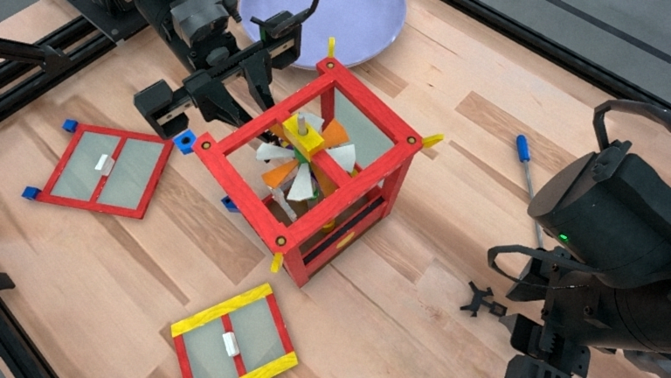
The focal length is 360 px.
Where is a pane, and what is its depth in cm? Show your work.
Location: (245, 345)
Edges: (179, 363), (284, 324)
Size in pixels = sqrt((284 - 179)^2 + (363 - 324)^2) = 112 px
True size: about 11.2 cm
Depth = focal length * true size / size in pixels = 360 * 11.2 / 112 = 36.0 cm
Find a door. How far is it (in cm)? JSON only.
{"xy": [119, 174], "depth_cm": 45.4}
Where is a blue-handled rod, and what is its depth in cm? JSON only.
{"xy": [522, 143], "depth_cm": 46.8}
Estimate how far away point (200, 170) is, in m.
0.462
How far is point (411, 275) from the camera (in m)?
0.409
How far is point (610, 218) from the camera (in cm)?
18.9
